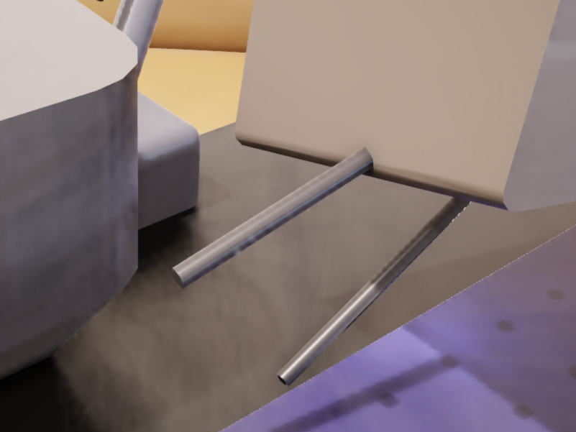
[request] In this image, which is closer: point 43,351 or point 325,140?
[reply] point 325,140
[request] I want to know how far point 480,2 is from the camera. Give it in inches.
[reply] about 8.4 inches
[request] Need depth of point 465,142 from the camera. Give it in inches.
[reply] about 8.8 inches
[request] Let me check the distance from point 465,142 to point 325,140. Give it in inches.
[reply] about 2.1 inches
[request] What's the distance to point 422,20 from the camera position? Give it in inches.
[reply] about 9.1 inches
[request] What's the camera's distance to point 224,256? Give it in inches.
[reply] about 9.4 inches
